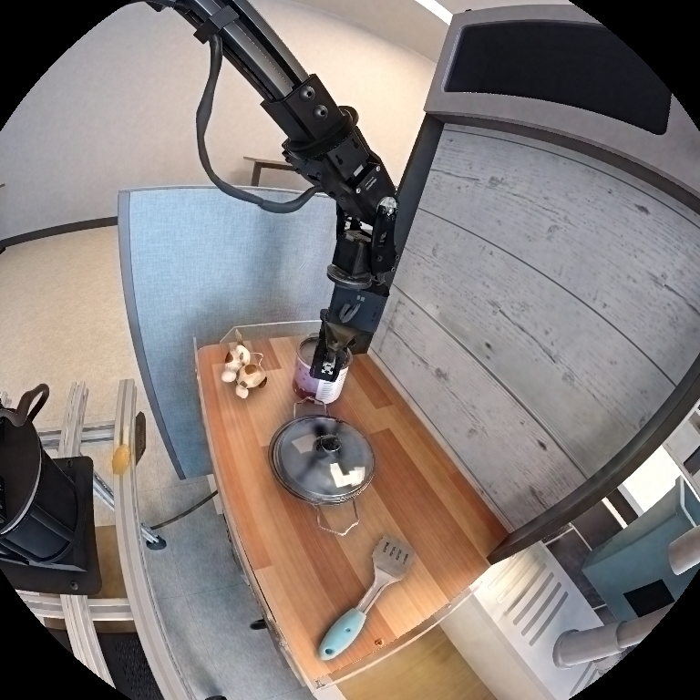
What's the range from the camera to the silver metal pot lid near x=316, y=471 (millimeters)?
213
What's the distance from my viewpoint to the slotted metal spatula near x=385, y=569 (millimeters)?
177
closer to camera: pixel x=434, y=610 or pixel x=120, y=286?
pixel x=434, y=610
